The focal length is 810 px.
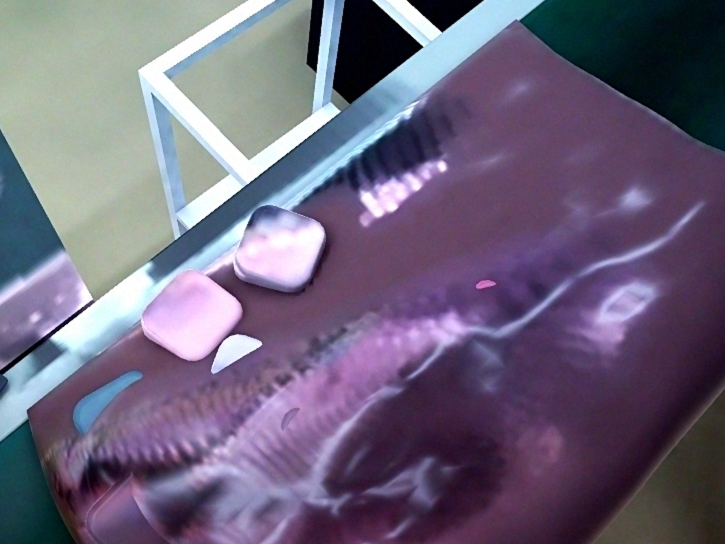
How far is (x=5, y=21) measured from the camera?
1856mm

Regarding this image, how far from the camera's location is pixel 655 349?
753 mm

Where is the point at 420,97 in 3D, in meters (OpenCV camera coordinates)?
(0.071, -0.215, 1.002)

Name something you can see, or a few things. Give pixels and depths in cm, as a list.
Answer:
- heaped housing [106, 516]: 70.7 cm

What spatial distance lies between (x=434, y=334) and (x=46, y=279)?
0.422 meters

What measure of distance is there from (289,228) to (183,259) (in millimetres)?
135

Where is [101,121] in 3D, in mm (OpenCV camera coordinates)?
(-575, -331, 1786)

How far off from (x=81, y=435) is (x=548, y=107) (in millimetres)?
625

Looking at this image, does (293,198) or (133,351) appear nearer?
(133,351)

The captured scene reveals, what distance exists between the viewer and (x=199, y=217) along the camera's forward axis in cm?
150.7

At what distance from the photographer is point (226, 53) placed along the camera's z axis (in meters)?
1.895

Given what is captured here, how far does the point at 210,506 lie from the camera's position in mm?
707

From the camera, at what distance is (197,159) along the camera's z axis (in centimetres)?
177.9

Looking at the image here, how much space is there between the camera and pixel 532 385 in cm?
72.6

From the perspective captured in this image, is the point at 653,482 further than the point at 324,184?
Yes

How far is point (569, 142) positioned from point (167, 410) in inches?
20.60

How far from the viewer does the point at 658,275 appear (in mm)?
793

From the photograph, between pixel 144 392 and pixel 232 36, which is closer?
pixel 144 392
